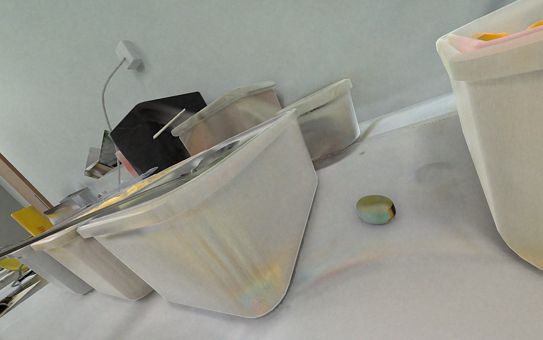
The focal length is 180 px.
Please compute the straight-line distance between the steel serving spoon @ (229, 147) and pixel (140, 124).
Around 26.4 cm, point to point.
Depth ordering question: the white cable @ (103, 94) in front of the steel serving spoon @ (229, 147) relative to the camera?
nope
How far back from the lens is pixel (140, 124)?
It's 39.4 cm away.
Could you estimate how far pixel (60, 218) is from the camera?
Looks like 117.4 cm.
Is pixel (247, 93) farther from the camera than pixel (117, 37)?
nope
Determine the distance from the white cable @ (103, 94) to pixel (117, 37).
Somewhere around 21.0 cm.
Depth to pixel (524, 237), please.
Maybe 7.9 cm.
